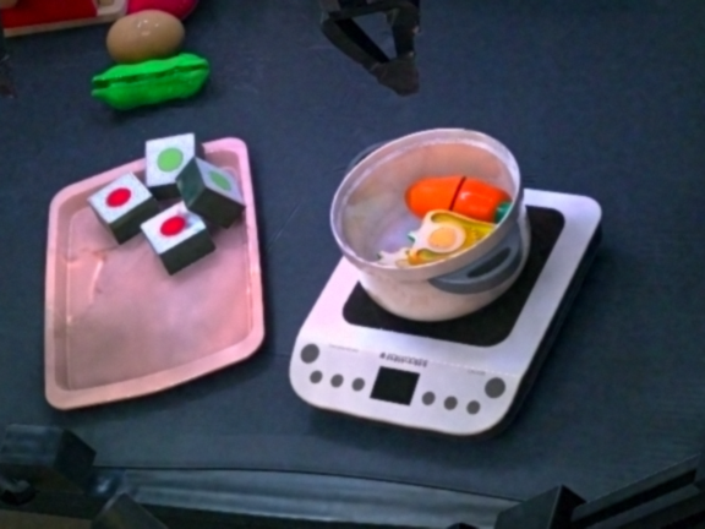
In terms of distance to the camera, between the spot at pixel (255,418) and the spot at pixel (0,119) the larger belongs to the spot at pixel (0,119).
From the lens, the block @ (185,228) is about 1262 mm away.
In the depth comparison of the spot at pixel (39,176) and the spot at pixel (264,418), the closer one is the spot at pixel (264,418).
